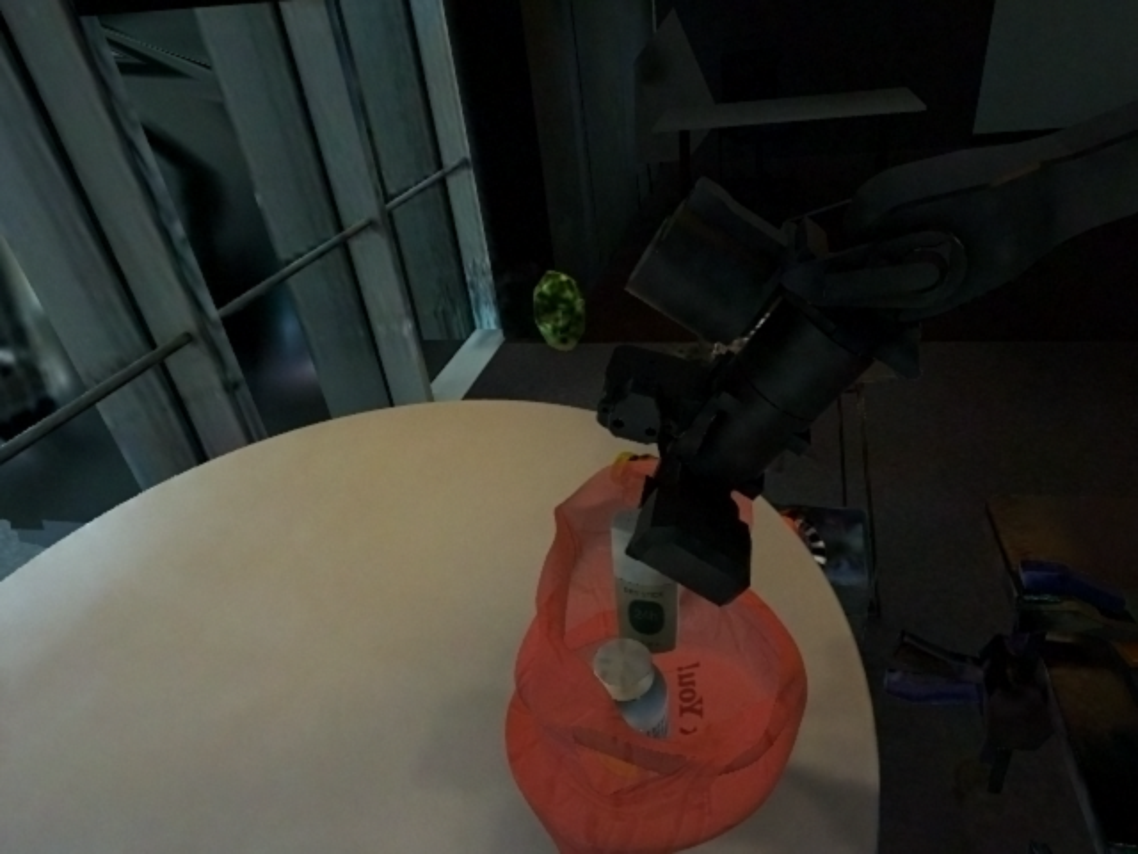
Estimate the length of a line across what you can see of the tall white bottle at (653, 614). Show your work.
Real span ≈ 4.5 cm
Opposite edges: (617, 614), (678, 614)
Span in the image = 678 - 617 = 61 px
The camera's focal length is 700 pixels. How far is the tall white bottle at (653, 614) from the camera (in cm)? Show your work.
Depth = focal length × real span / span in the image = 700 × 4.5 / 61 = 51.6 cm
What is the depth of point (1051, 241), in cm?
30.1
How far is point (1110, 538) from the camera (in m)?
0.630
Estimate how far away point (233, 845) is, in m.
0.498
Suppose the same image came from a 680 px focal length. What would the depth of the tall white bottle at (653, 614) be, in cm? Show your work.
Depth = focal length × real span / span in the image = 680 × 4.5 / 61 = 50.2 cm
